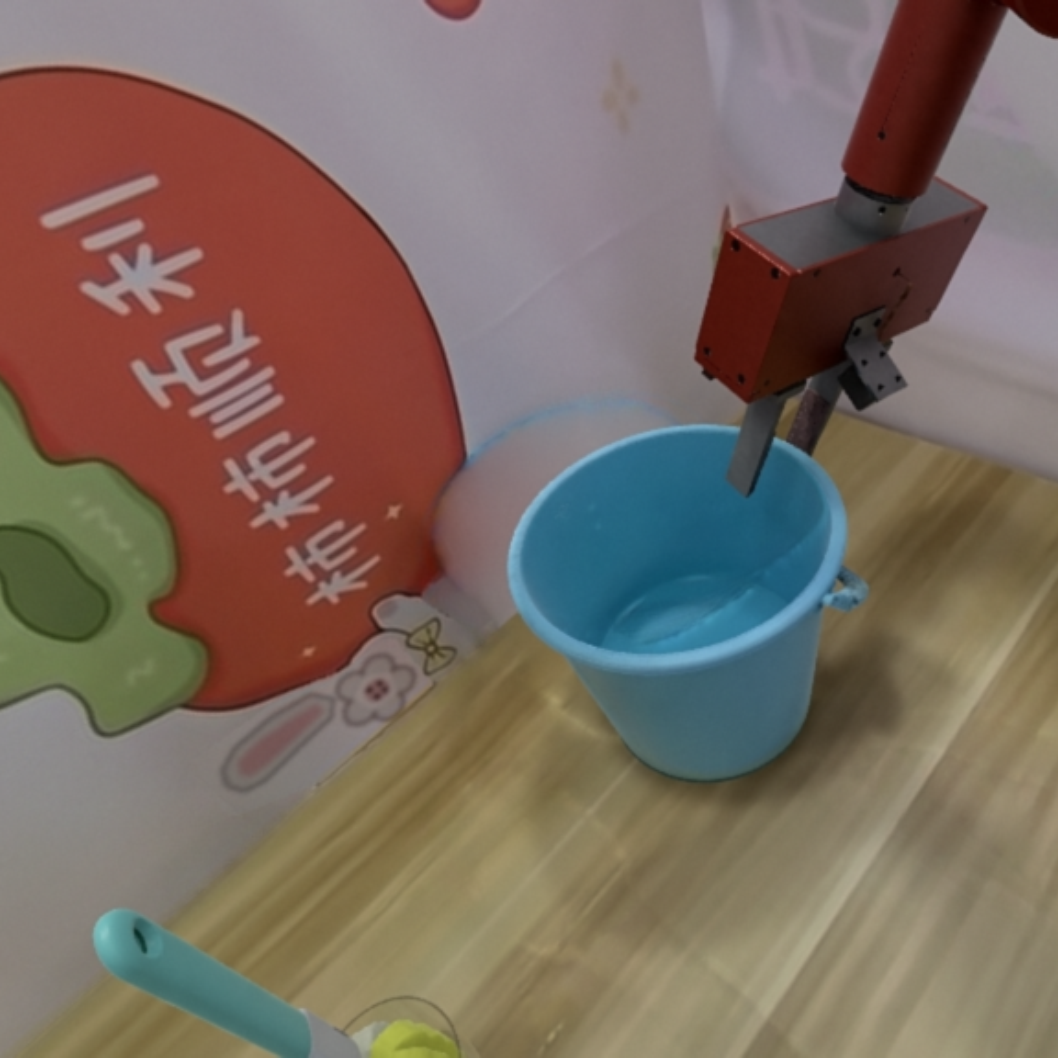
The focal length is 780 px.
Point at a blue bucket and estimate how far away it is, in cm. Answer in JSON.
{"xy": [627, 550], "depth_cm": 58.1}
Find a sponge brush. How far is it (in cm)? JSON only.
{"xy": [193, 992], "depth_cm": 24.9}
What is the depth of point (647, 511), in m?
0.57
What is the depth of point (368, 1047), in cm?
35.8
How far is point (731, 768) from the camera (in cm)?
52.0
